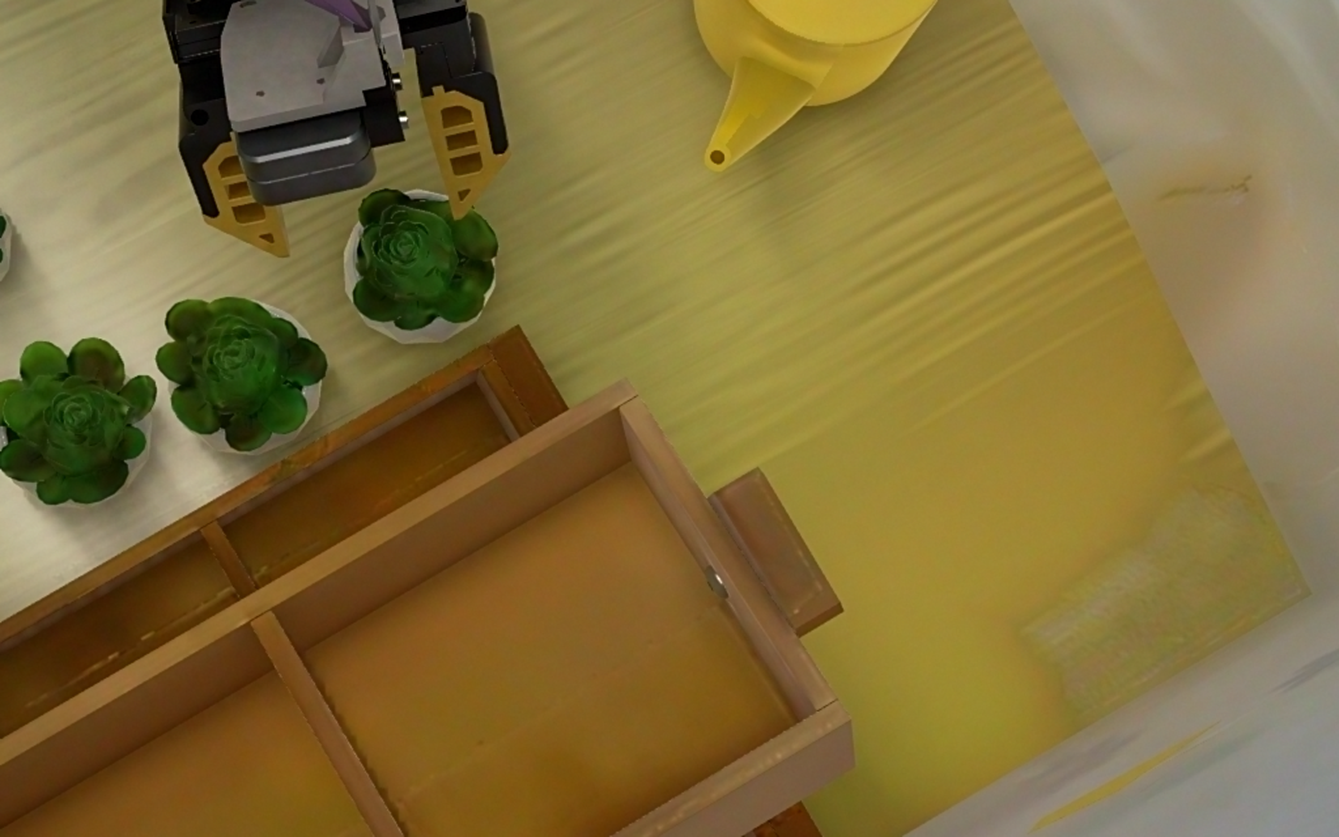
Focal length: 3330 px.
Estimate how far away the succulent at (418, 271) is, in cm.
133.6
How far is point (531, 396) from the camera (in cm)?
130.5
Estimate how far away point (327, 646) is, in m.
1.01
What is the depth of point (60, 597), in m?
1.28
